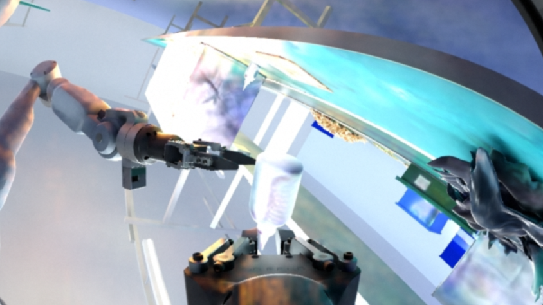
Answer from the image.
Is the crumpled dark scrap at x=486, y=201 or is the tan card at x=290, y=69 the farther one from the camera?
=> The tan card.
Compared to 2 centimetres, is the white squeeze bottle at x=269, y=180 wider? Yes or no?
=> Yes.
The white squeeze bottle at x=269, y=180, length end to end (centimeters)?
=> 6.5 centimetres.
